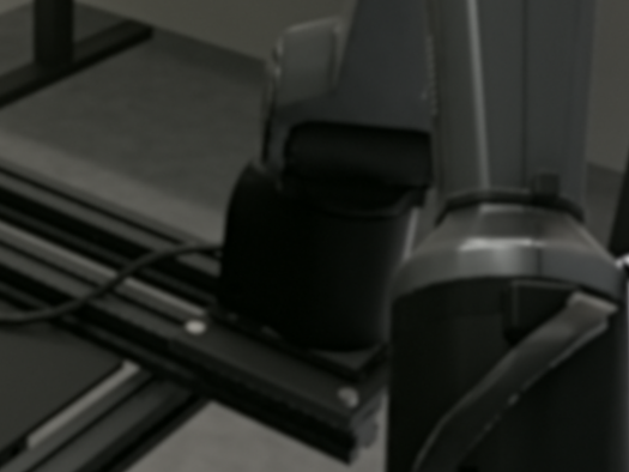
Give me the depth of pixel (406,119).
657 millimetres

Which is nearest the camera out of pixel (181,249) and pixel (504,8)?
pixel (504,8)

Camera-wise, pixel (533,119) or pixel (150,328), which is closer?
pixel (533,119)

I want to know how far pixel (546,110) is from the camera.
351 millimetres

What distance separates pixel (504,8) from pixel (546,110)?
29 millimetres

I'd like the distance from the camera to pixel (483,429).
277 millimetres

